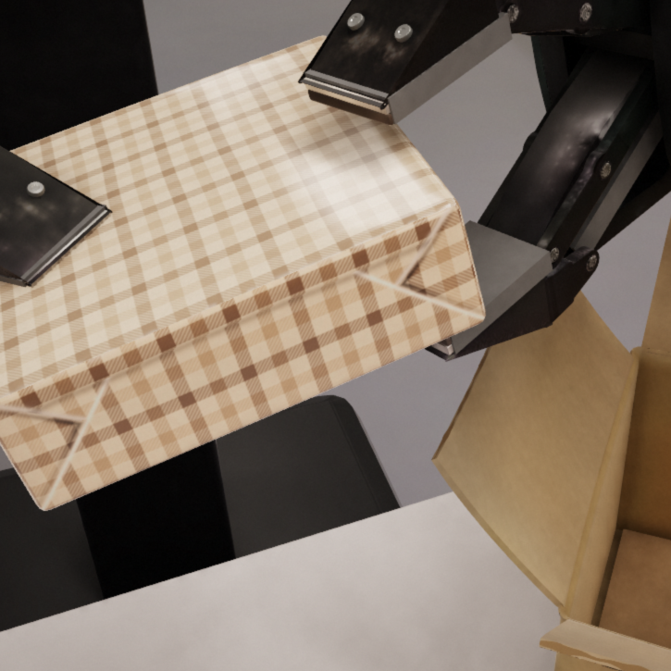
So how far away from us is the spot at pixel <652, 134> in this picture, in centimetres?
29.2 centimetres
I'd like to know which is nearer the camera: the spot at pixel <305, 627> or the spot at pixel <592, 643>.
The spot at pixel <592, 643>
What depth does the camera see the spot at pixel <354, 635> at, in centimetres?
46.0 centimetres
